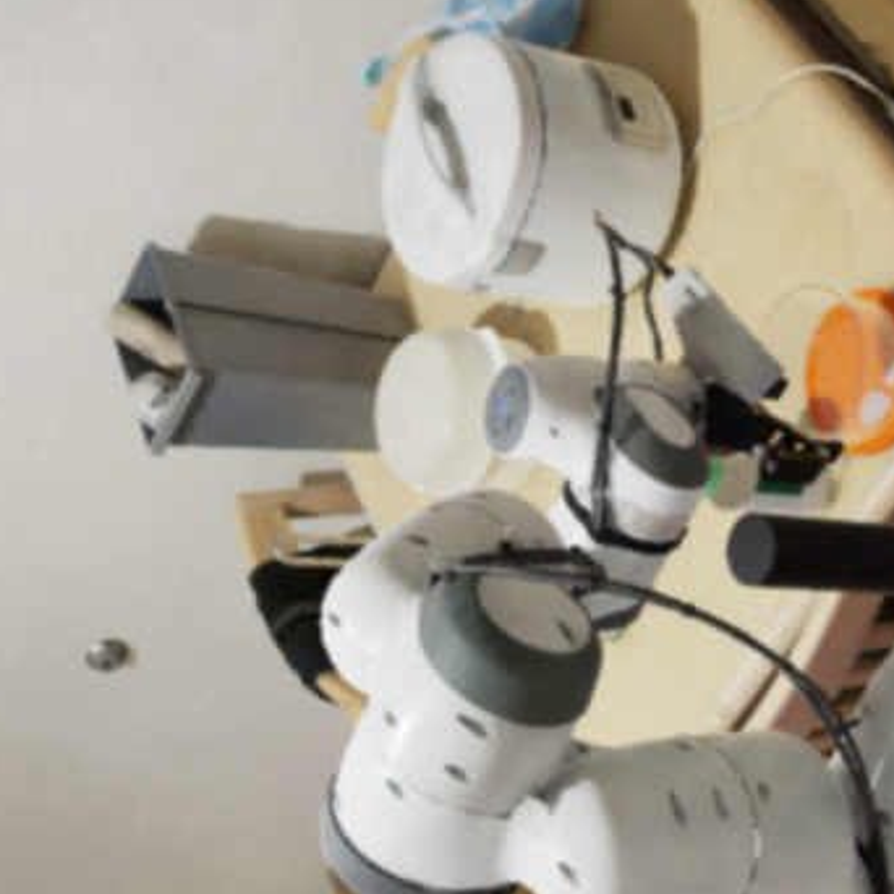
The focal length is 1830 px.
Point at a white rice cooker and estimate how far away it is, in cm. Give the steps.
Pixel: (466, 145)
Opposite edges: (387, 143), (676, 211)
Size in pixels = √((676 - 387)² + (211 - 143)²) = 297 px
True size ≈ 32.9 cm
Depth = focal length × true size / size in pixels = 1830 × 32.9 / 297 = 202.7 cm
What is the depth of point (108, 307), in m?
2.349
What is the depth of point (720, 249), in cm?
192.4
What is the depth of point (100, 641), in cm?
277.9
